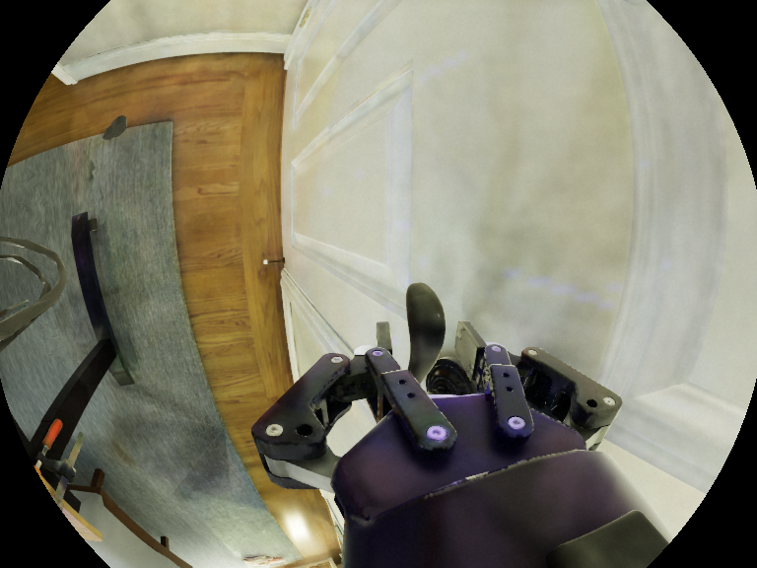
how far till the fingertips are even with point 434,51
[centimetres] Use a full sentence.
The axial distance from the jaws to point 434,51 is 5.1 cm.
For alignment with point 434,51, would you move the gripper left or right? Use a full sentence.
Relative to my fingers, point 434,51 is on my right.
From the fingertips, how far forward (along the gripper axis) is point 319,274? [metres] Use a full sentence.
The fingertips would come level with point 319,274 after a forward move of 0.351 m.
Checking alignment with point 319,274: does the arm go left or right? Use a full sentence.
The lateral correction needed for point 319,274 is to the left.
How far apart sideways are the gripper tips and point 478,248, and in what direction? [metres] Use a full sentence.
I need to move sideways to line up with point 478,248, and the move is 0.038 m to the right.
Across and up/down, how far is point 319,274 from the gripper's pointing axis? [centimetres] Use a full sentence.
The sideways and vertical offset from the gripper's axis to point 319,274 is 14.0 cm to the left and 3.7 cm down.
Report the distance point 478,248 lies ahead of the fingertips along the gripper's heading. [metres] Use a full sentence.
Depth-wise, along the approach, point 478,248 lies in front of the fingers by 0.014 m.
